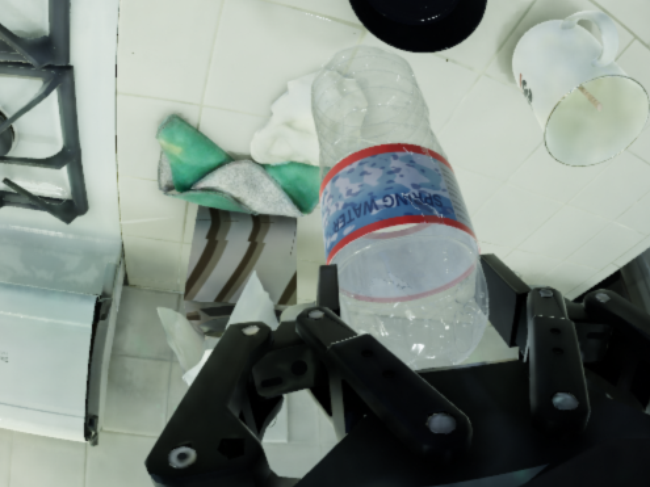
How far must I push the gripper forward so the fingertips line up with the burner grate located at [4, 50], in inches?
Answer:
6.7 inches.
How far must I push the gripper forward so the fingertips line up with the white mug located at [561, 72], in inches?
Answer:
4.5 inches.
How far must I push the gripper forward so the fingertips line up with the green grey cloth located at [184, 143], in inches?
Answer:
9.3 inches.
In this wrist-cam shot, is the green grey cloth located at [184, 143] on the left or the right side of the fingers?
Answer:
Left.
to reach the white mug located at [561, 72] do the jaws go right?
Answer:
Yes.
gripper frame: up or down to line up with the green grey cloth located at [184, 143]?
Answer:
Up.
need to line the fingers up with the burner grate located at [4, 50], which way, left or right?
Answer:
Left.
